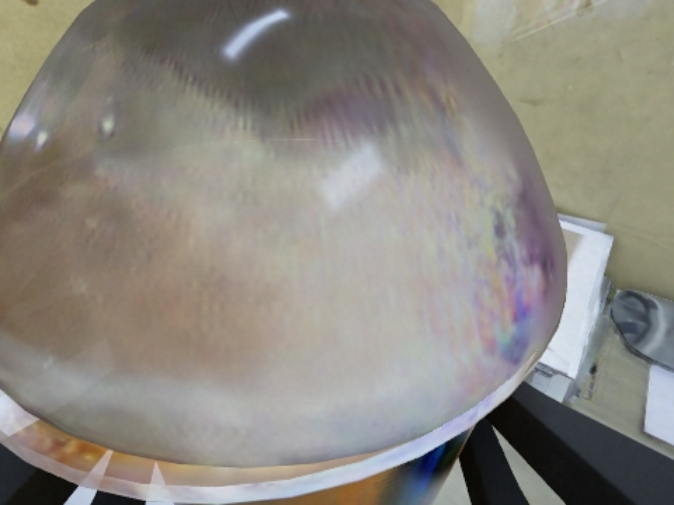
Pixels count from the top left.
depth of the grey sock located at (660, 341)
Round it. Tell me briefly. 14in, roughly.
depth of the flat rectangular panel located at (573, 361)
Round it. Tell me briefly. 11in, roughly.
Need to align with the flat rectangular panel located at (573, 361): what's my horizontal and vertical correction? Round it. Answer in a sentence. Move the gripper 7in right and 5in down.
How far across, left or right, is the grey sock from the jaws? Round it. Tell me briefly. 12in right or so.
